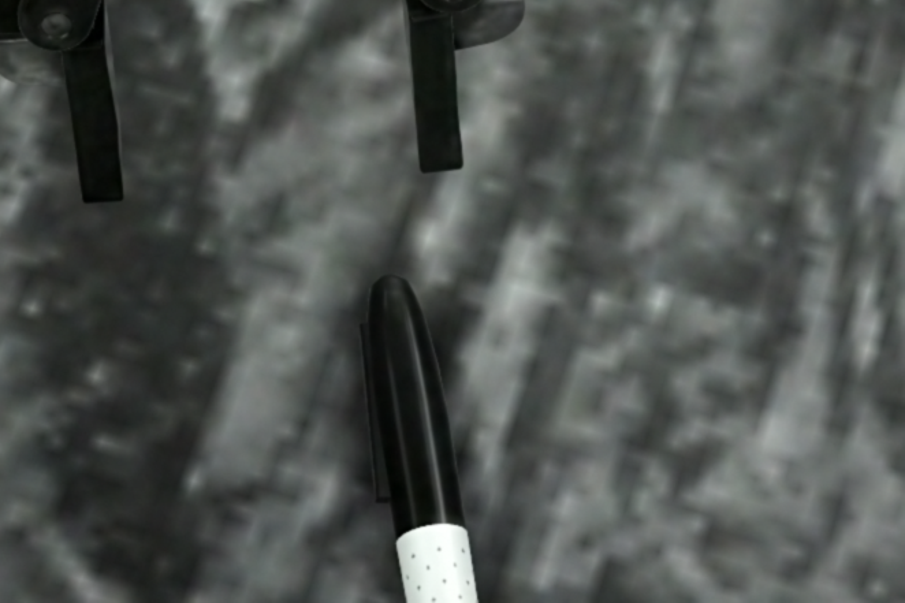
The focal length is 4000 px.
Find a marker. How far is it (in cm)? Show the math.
Location: (439, 562)
Opposite edges: (401, 571), (471, 561)
Apparent size = √((471 − 401)² + (571 − 561)²) = 71 px
Real size ≈ 1.2 cm
Distance = focal length × real size / apparent size = 4000 × 1.2 / 71 = 67.6 cm
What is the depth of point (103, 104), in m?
0.65
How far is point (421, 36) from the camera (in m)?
0.64
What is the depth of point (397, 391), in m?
0.68
